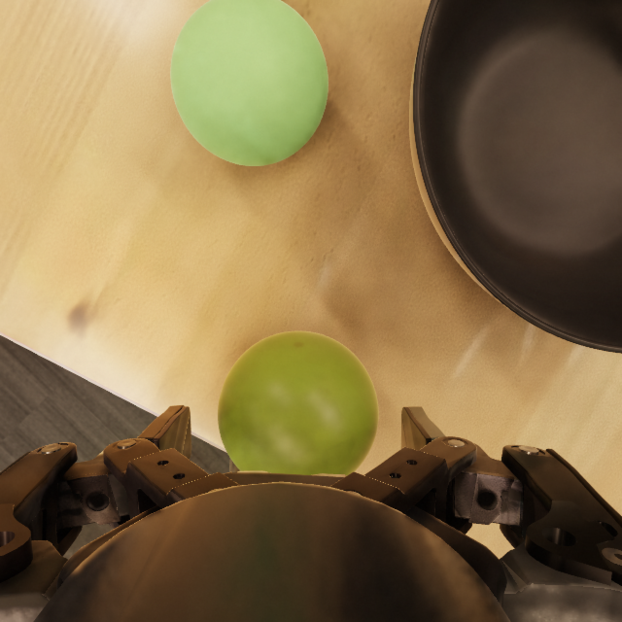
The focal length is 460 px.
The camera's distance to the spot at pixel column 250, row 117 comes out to 15.8 cm.
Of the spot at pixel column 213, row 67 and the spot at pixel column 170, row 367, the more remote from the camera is the spot at pixel column 170, row 367.
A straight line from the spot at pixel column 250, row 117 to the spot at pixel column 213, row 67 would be 1.9 cm long.
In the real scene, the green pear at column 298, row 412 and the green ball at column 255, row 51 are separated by 12.2 cm, point to point.
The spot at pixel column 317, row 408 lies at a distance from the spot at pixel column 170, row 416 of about 5.3 cm.
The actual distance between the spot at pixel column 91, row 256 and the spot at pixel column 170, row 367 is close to 6.4 cm.
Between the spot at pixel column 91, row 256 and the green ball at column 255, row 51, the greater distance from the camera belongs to the spot at pixel column 91, row 256.
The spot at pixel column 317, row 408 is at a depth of 16.0 cm.
